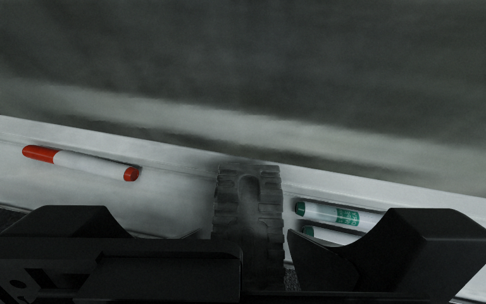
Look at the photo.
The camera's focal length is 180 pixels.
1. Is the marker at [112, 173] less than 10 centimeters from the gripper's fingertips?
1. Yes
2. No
2. No
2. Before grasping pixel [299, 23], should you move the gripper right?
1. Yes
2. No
1. Yes
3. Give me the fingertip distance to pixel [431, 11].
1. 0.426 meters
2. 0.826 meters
1. 0.426 meters
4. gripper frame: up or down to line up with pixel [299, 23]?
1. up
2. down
1. up
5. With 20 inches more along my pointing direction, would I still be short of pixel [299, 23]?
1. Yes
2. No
2. No
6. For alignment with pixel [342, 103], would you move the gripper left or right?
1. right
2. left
1. right
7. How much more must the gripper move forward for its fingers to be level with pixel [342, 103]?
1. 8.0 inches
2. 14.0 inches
2. 14.0 inches
